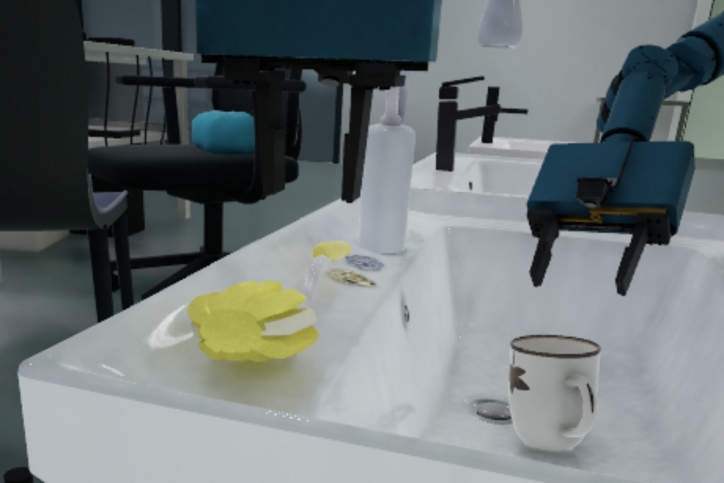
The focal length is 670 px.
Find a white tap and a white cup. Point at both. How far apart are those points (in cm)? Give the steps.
White tap: at (384, 167), depth ~ 62.8 cm
White cup: at (561, 411), depth ~ 57.5 cm
Gap across the image ~ 26.7 cm
Depth gap = 62.8 - 57.5 = 5.3 cm
Total distance = sqrt(gap across the image**2 + depth gap**2) = sqrt(26.7**2 + 5.3**2) = 27.2 cm
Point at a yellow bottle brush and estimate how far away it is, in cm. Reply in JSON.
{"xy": [277, 329], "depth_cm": 32.8}
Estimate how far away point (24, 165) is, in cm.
96.1
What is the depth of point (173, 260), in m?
1.972
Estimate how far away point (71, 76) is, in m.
0.937
